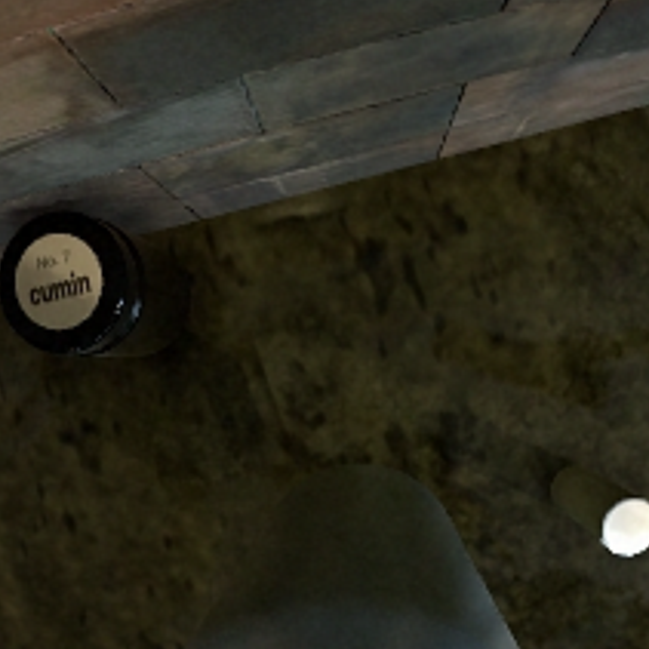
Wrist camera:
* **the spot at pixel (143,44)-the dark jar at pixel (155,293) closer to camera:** spot at pixel (143,44)
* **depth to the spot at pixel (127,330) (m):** 0.250
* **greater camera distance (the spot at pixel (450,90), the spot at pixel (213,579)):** spot at pixel (213,579)
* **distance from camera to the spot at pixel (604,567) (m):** 0.308
